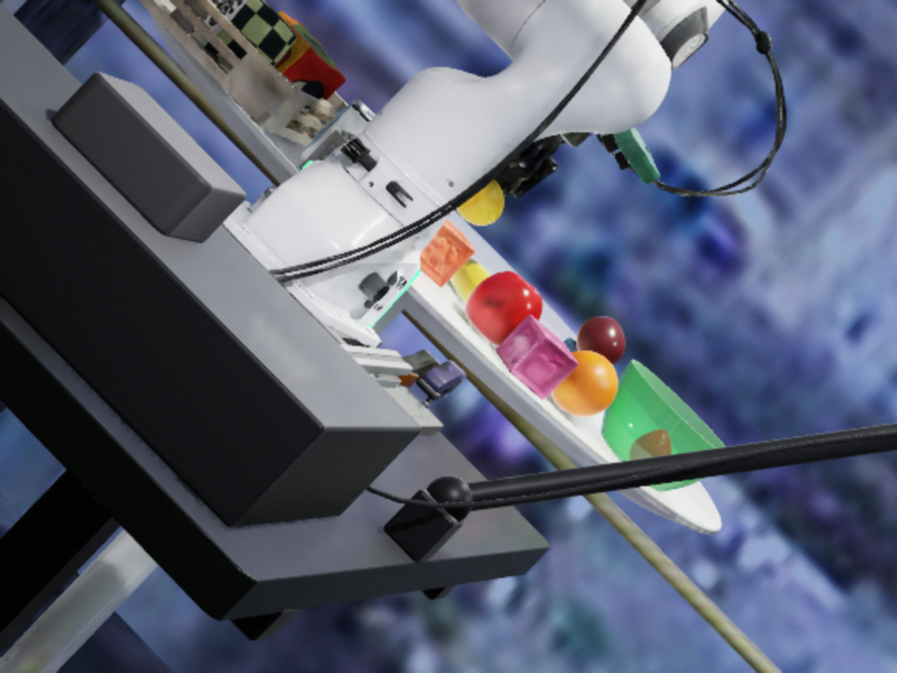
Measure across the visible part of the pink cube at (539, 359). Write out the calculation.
Actual size ≈ 7.3 cm
Endpoints: (512, 332), (561, 381)
Size in pixels = √((561 − 512)² + (381 − 332)²) = 69 px
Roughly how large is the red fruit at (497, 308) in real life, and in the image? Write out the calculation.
Actual size ≈ 7.4 cm
Endpoints: (472, 325), (532, 286)
Size in pixels = √((532 − 472)² + (325 − 286)²) = 72 px
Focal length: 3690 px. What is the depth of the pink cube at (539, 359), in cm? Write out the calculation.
Distance = focal length × actual size / size in pixels = 3690 × 7.3 / 69 = 390.4 cm
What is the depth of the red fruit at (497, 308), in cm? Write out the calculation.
Distance = focal length × actual size / size in pixels = 3690 × 7.4 / 72 = 379.2 cm
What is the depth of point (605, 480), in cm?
301.1
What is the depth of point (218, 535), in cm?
246.6
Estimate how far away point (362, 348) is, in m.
3.321
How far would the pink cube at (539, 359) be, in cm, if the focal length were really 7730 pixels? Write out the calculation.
Distance = focal length × actual size / size in pixels = 7730 × 7.3 / 69 = 817.8 cm
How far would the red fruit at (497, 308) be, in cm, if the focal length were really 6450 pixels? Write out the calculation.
Distance = focal length × actual size / size in pixels = 6450 × 7.4 / 72 = 662.9 cm
